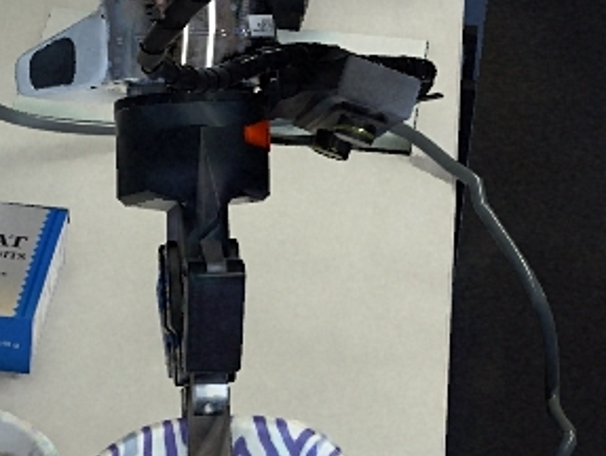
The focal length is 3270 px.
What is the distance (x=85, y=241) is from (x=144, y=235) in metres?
0.042

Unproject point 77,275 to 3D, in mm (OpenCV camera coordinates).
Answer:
(-150, 32, 2179)

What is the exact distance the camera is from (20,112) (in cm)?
229.4

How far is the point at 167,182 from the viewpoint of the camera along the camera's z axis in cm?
154.5

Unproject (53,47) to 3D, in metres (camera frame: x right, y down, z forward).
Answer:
(-0.121, -0.088, 1.590)

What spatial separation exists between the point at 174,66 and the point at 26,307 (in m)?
0.636

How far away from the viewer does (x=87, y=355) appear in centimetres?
208.8

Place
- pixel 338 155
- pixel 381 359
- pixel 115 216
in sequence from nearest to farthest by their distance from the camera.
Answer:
1. pixel 338 155
2. pixel 381 359
3. pixel 115 216

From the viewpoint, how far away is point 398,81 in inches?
60.63

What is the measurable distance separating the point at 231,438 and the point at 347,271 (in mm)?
658

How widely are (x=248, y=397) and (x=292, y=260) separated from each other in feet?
0.606

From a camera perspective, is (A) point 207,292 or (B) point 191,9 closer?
(B) point 191,9

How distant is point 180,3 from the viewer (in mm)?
1382

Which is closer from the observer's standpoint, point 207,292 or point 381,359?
point 207,292

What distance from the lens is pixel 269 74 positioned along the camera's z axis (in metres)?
1.563

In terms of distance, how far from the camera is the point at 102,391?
80.75 inches

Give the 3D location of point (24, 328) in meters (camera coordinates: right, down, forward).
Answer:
(-0.174, 0.063, 2.046)

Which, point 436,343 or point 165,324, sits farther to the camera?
point 436,343

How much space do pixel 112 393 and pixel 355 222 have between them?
294 millimetres

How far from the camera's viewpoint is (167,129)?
1.548 meters

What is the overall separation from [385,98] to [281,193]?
2.526 ft

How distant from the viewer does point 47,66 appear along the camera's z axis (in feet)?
5.224

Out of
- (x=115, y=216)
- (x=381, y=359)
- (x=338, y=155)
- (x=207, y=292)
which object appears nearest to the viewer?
(x=207, y=292)
